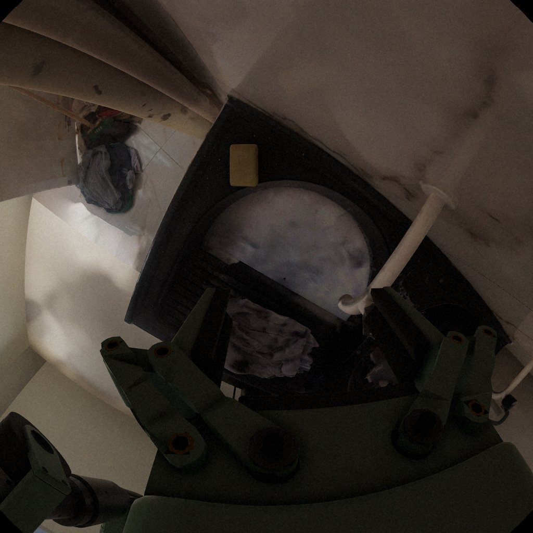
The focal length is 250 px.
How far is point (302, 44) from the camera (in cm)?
10.2
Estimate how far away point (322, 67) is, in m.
0.119
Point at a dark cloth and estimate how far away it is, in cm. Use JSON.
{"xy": [102, 140], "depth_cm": 102.7}
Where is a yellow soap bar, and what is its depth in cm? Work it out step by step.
Position in the image: (240, 168)
Opposite edges: (229, 165), (258, 165)
Apparent size = 258 - 229 = 29 px
True size ≈ 4.7 cm
Depth = focal length · true size / apparent size = 250 · 4.7 / 29 = 40.5 cm
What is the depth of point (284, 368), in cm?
52.3
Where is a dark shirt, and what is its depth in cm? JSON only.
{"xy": [122, 170], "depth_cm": 112.2}
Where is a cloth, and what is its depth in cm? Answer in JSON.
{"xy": [134, 166], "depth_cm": 114.7}
